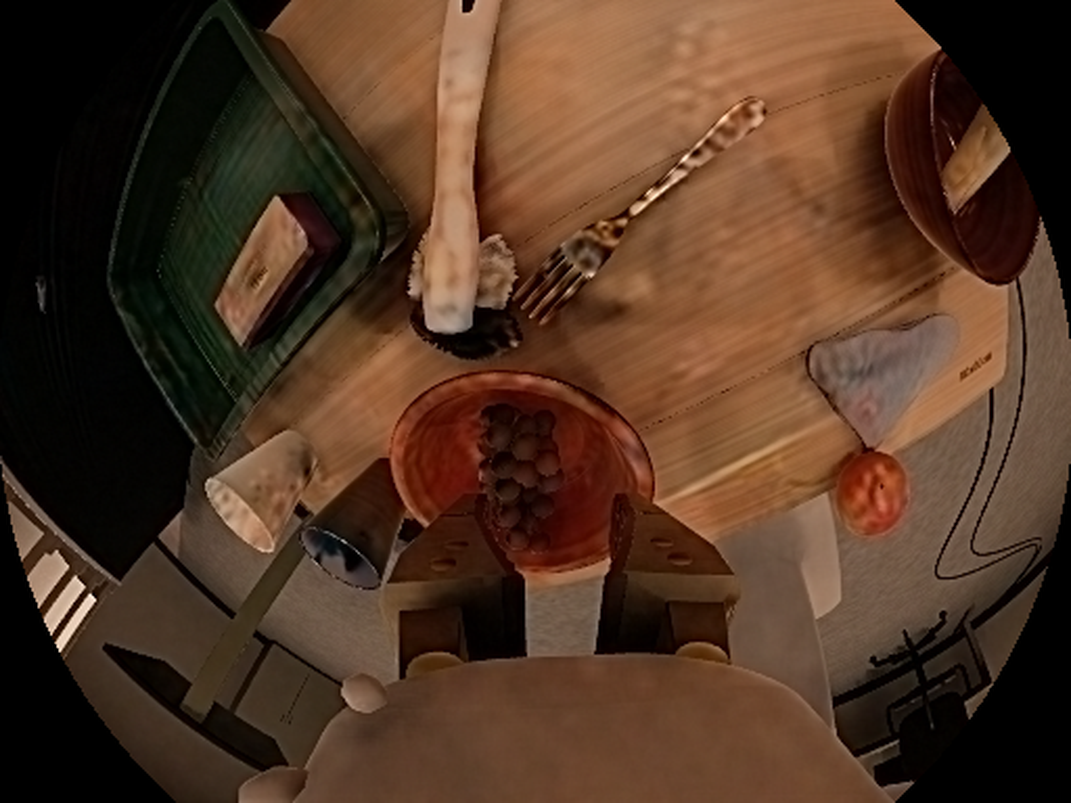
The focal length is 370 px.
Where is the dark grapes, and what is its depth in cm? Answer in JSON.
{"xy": [500, 469], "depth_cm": 20.7}
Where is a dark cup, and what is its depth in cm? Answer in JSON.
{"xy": [346, 523], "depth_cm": 23.2}
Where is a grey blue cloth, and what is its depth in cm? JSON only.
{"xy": [898, 364], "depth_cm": 18.0}
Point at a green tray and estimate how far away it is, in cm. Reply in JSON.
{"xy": [262, 118], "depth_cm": 17.0}
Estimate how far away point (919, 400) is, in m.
0.196
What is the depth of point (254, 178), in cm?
19.7
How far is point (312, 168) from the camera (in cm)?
19.2
